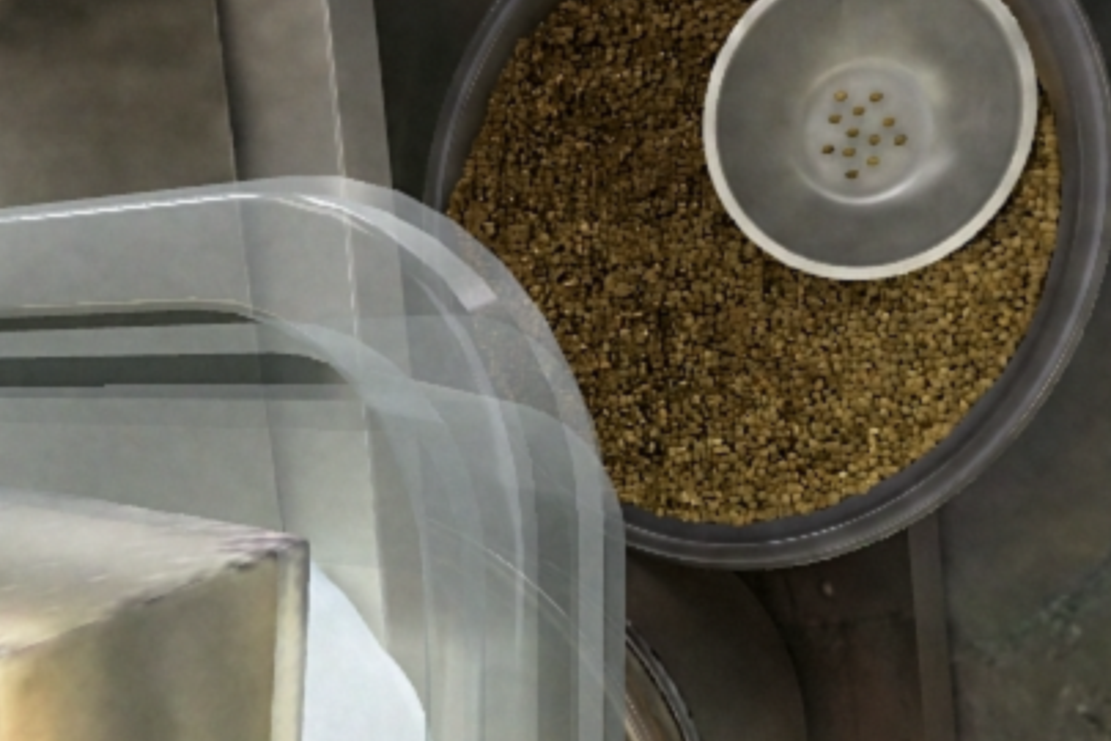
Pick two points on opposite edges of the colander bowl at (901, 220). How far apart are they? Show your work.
Physical span ≈ 24.9 cm
Edge pixels: (702, 112), (1036, 112)
Apparent span = 1036 - 702 = 334 px
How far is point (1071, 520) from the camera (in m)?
1.11
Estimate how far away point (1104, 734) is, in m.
1.11
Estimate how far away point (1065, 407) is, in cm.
110.3
